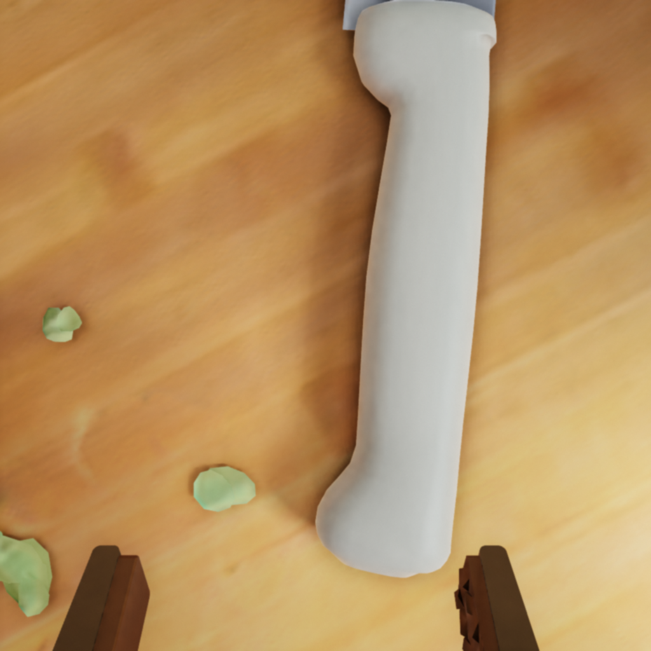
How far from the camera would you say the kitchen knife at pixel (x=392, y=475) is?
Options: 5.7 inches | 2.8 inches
5.7 inches
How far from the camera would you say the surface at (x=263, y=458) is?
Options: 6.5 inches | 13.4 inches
6.5 inches
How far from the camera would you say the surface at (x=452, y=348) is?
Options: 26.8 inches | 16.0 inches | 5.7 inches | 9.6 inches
5.7 inches
